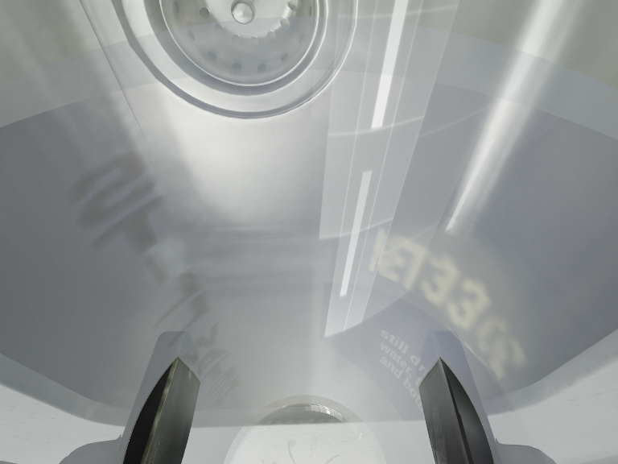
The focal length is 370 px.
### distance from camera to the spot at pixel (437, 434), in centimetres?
Maybe 8.9 centimetres.

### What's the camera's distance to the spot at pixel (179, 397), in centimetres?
Roughly 8.9 centimetres from the viewpoint.

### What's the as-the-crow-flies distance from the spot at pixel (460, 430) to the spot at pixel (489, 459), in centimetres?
Around 0.7 centimetres, point to point.

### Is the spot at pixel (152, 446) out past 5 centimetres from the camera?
Yep

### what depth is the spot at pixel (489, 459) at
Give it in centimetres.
It's 7.1 centimetres away.

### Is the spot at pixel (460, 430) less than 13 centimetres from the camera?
Yep

